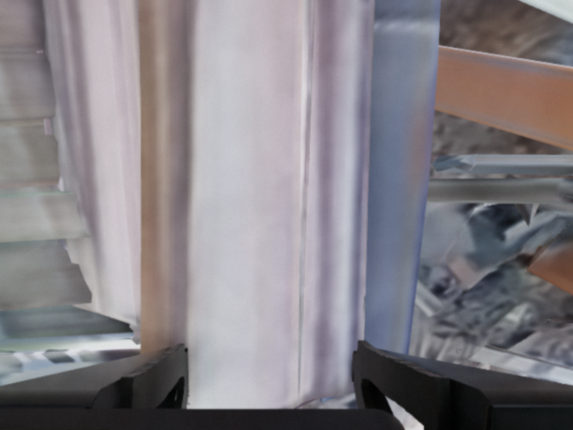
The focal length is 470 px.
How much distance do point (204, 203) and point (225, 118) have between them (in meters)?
0.026

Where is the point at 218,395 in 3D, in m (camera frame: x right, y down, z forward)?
(-0.023, 0.059, 0.153)

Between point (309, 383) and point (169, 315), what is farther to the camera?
point (309, 383)

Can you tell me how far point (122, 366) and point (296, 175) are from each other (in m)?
0.074

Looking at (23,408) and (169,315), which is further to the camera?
(169,315)

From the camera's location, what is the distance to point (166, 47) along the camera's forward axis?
0.125 m

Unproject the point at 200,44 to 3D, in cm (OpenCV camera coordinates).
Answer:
(-2.5, -4.8, 12.9)

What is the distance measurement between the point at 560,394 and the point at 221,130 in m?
0.099

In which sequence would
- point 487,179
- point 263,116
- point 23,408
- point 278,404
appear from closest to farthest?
point 23,408 < point 263,116 < point 278,404 < point 487,179

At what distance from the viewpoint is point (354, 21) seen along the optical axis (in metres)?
0.140

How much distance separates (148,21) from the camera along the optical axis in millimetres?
124

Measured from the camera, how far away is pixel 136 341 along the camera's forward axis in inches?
6.05

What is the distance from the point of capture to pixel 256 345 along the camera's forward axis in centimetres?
15.1

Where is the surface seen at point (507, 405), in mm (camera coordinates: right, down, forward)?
(36, 31, 79)

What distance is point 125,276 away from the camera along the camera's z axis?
0.489ft

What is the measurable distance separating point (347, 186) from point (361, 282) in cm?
3.5

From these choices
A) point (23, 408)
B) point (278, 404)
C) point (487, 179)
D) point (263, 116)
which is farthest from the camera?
point (487, 179)

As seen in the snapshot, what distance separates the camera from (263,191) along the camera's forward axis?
140 millimetres

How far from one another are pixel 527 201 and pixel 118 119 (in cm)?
30.2

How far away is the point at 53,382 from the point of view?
0.083m

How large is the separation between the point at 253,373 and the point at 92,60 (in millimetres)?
109

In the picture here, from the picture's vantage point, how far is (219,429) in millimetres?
69
